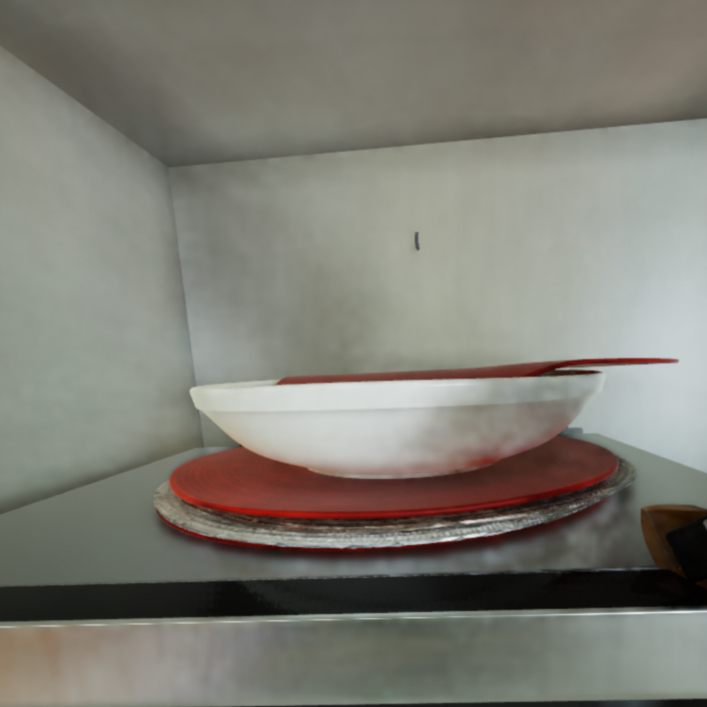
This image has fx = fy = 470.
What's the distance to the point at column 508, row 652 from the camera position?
15.7 centimeters

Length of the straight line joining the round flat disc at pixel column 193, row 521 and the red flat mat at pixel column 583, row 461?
27.7 centimeters

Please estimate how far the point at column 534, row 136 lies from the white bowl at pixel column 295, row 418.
55.1 centimeters

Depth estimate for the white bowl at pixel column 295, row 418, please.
27.5 centimeters

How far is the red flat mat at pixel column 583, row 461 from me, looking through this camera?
33.3 centimeters

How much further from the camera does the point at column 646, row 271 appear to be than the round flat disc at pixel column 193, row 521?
32.5 centimeters

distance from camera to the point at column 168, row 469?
50.9 centimeters

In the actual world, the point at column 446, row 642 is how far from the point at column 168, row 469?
41.4 centimeters

